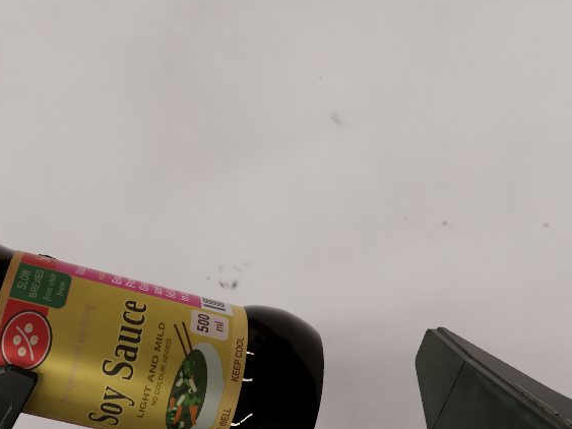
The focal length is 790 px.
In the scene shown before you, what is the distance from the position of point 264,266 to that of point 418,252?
9.9cm

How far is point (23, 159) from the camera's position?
2.041 ft

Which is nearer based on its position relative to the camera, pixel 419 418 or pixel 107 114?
pixel 419 418

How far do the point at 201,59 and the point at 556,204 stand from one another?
0.24 m

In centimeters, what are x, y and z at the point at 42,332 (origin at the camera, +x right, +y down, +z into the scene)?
(-8.9, 4.4, 28.5)

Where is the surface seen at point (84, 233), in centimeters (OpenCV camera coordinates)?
(-15.0, 1.4, 58.1)

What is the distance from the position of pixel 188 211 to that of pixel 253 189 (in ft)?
0.18

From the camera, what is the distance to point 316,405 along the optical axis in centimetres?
31.1

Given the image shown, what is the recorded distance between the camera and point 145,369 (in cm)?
29.4

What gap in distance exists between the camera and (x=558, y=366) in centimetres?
39.5

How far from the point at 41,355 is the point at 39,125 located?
14.32 inches

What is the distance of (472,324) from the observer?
1.368ft

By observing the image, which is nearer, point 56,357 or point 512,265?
point 56,357

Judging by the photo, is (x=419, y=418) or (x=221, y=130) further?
(x=221, y=130)

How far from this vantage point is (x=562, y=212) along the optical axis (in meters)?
0.39

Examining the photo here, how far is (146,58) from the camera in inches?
21.29

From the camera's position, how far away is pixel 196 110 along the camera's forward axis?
1.693 feet
